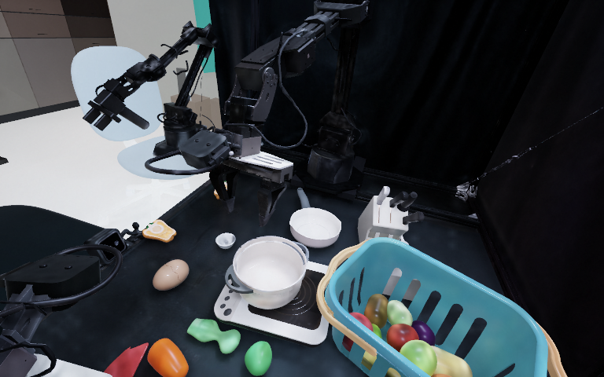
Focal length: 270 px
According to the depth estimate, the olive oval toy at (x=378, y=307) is 0.436m from the camera.
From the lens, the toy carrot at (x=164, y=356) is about 0.348m away.
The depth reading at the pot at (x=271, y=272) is 0.477m.
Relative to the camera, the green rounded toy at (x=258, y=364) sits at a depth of 0.354m.
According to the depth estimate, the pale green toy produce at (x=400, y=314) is 0.417m from the camera.
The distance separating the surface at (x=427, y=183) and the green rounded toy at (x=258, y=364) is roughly 0.737m.
